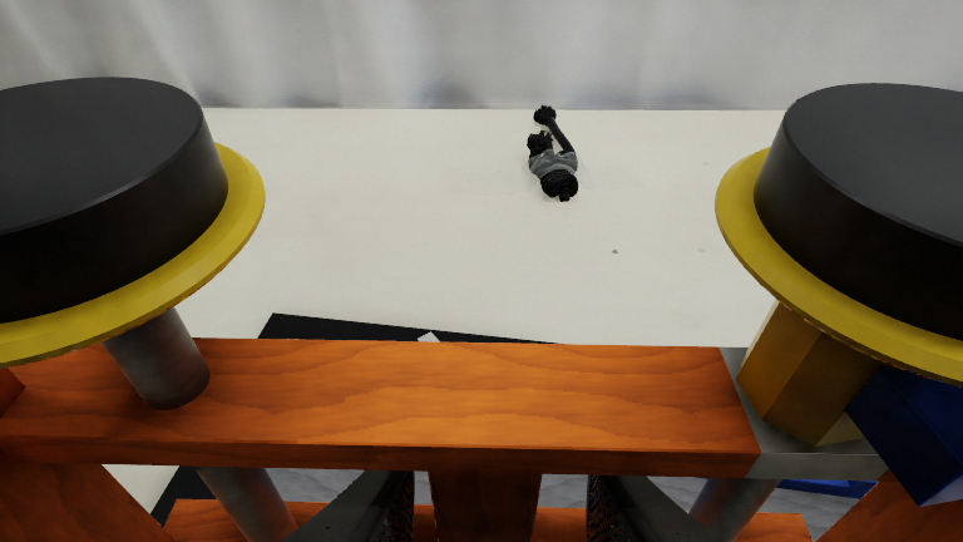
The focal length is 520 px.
Measured in the wrist cam image, the point at 498,152's vertical distance from the end effector's aim line is 7.7 cm up.
The left/right displacement of the point at 734,318 relative to the tool tip is 12.3 cm to the right.
Relative to my fingers, the point at 435,313 is on my left.
The forward offset of the point at 734,318 from the gripper's fingertips along the approach axis is 16.1 cm.
